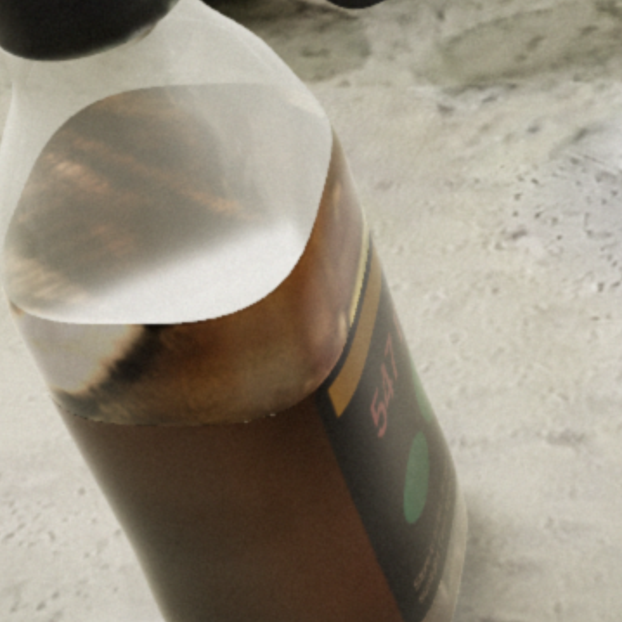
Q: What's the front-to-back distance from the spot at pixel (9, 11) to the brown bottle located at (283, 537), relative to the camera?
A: 8.6 centimetres.
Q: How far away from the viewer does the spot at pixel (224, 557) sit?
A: 40.1 centimetres.
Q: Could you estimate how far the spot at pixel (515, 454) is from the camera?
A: 48.1 centimetres.
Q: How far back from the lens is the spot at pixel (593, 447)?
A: 47.6 centimetres.
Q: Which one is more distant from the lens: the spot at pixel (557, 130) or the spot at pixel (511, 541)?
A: The spot at pixel (557, 130).
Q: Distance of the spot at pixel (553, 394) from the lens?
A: 49.0 centimetres.
